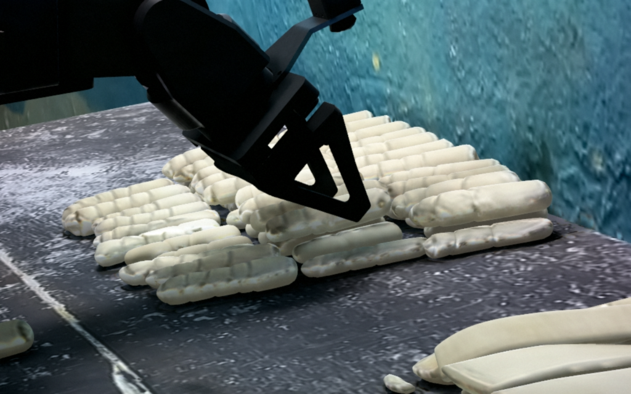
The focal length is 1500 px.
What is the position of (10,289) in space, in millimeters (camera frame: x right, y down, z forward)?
(-199, 60, 976)

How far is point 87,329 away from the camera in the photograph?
889mm

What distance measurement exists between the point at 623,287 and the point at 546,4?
205mm

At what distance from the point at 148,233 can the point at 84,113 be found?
98.9 centimetres

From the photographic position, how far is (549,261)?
3.044ft

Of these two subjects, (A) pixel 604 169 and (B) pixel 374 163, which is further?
(B) pixel 374 163

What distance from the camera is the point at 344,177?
3.065 feet

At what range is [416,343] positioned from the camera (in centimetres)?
81.8

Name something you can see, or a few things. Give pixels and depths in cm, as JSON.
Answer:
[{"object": "dough roll", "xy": [527, 197], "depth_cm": 96.2}]

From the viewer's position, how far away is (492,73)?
1053 millimetres

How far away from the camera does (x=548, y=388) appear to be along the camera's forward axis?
26.56 inches

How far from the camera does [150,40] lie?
854 mm

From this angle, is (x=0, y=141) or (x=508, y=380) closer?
(x=508, y=380)

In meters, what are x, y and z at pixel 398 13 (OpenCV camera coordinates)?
(0.064, -0.141, 1.151)

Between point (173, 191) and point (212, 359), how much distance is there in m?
0.301

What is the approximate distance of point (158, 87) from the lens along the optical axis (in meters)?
0.905

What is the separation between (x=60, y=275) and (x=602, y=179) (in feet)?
1.186

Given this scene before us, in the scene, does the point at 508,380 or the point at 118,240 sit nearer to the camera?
the point at 508,380
